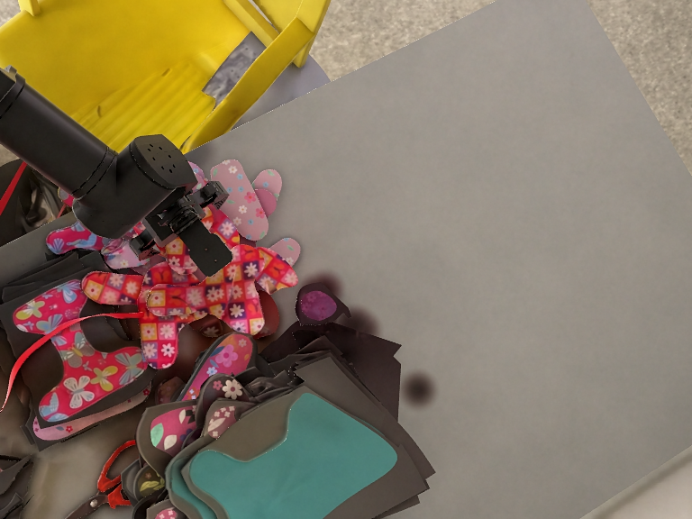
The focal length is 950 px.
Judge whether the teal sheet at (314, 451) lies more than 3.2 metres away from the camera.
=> Nope
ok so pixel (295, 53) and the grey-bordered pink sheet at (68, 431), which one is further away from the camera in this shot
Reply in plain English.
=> The farther one is pixel (295, 53).
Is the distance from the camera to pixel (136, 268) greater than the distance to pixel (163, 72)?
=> Nope
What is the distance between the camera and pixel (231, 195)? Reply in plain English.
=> The camera is 1.54 metres from pixel (231, 195).
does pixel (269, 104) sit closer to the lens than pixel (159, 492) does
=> Nope
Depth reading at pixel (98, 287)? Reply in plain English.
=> Somewhere near 1.49 metres.
